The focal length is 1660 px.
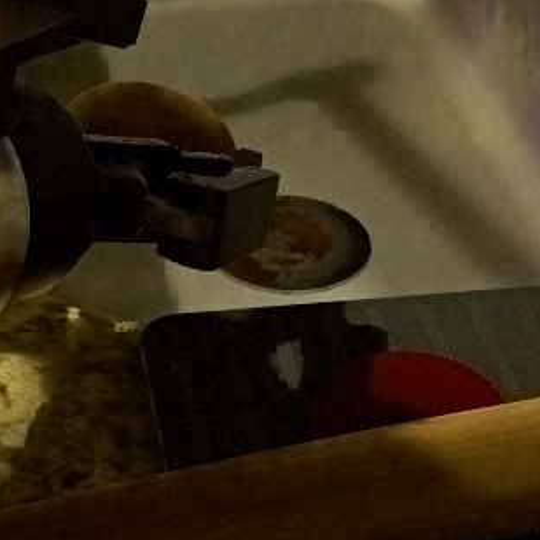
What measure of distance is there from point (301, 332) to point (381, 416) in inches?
2.46

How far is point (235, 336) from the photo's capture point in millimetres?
602

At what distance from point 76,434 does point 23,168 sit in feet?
0.424

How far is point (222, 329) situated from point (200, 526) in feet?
0.448

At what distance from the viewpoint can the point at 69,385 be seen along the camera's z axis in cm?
59.4

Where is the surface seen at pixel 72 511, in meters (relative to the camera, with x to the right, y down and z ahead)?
(-0.057, 0.069, 0.477)

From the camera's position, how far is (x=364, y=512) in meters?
0.488

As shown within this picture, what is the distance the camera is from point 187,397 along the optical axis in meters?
0.572

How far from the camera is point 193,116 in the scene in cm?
61.1

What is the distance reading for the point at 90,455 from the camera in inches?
22.23

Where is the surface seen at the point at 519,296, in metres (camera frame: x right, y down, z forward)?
(0.095, 0.010, 0.631)

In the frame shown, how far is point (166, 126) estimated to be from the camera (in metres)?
0.604

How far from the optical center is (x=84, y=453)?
1.854ft

